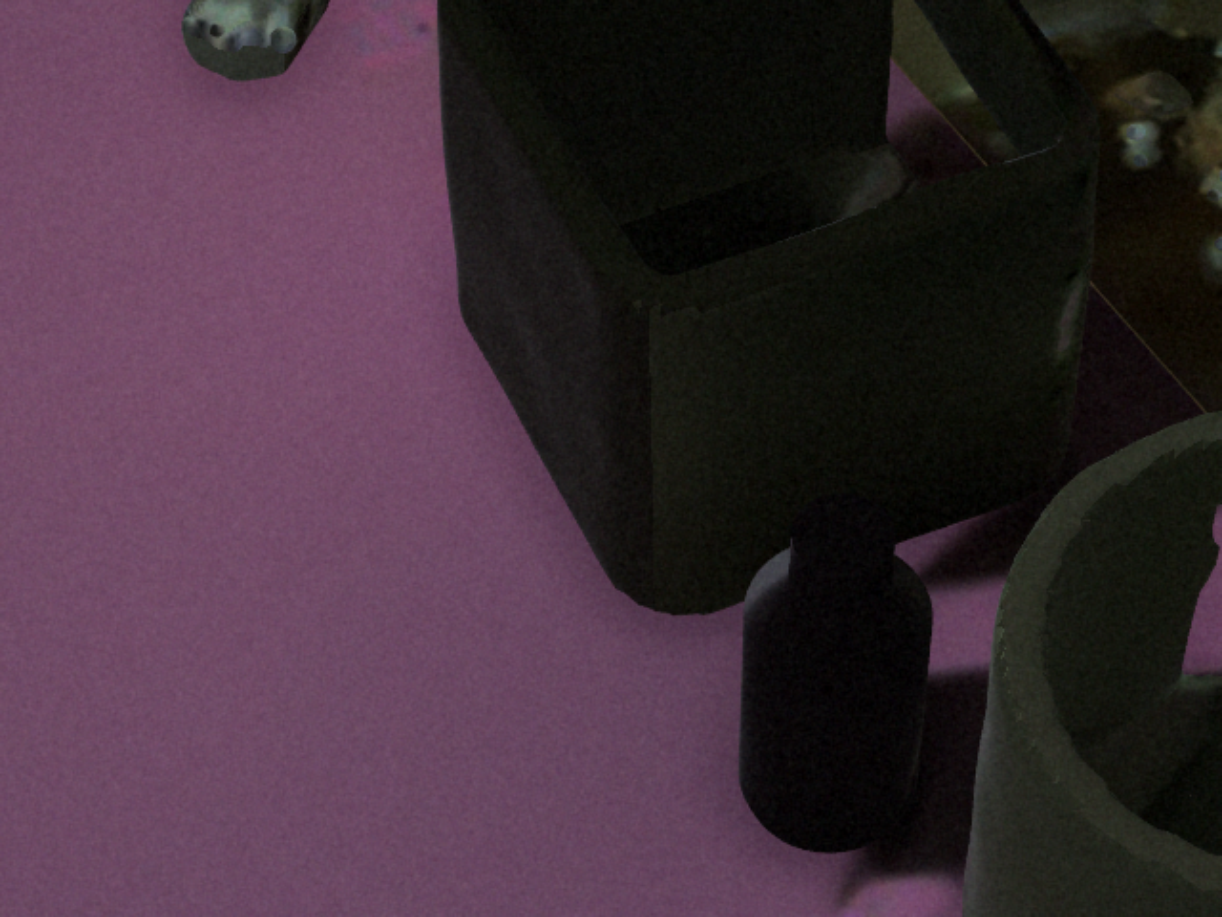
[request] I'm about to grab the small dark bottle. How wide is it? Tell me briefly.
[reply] Close to 0.026 m.
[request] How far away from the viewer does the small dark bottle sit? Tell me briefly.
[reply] Roughly 0.566 m from the viewpoint.
